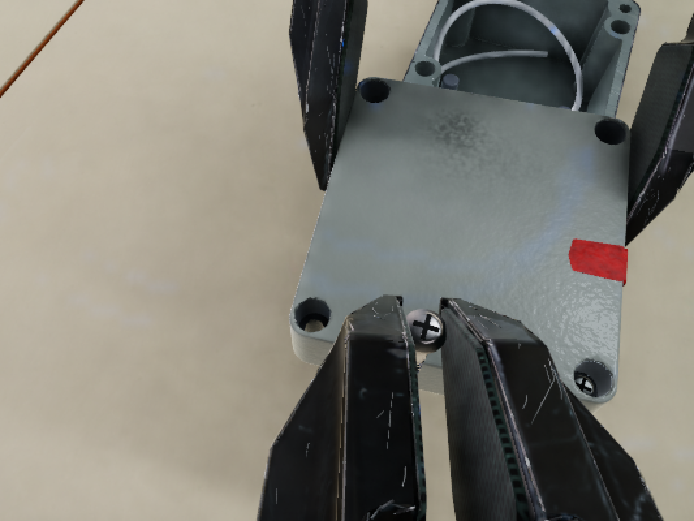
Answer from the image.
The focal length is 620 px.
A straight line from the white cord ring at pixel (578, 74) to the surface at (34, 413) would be 24.4 centimeters long.
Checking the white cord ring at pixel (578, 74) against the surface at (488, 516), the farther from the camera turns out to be the white cord ring at pixel (578, 74).
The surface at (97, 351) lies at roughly 22.0 centimeters from the camera.
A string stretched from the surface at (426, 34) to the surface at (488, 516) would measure 20.5 centimeters.
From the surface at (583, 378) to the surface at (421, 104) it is 8.1 centimeters.
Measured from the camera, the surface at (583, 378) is 14.3 centimeters away.
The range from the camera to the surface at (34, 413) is 21.0 centimeters.
